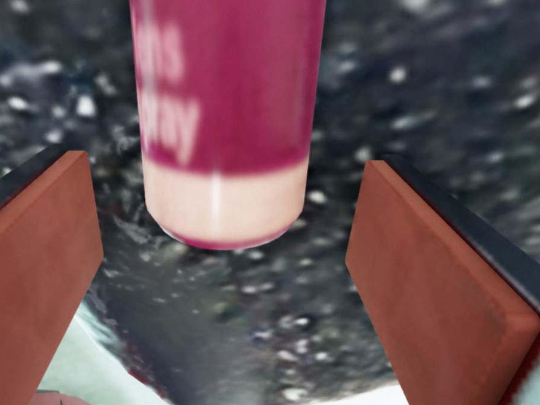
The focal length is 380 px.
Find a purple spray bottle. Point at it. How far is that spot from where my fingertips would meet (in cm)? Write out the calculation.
Where the fingertips would meet: pixel (227, 210), depth ≈ 7.4 cm
Purple spray bottle: pixel (222, 127), depth ≈ 5.3 cm
Forward = object depth - fingertip depth = 5.3 - 7.4 = -2.1 cm
Right of the fingertips ≈ 0.0 cm
Down from the fingertips ≈ -1.1 cm
Total distance = sqrt(forward^2 + right^2 + down^2) = sqrt((-2.1)^2 + 0.0^2 + (-1.1)^2) = 2.4 cm
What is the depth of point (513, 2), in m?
0.07
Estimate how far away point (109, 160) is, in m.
0.09
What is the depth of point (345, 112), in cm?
8.3
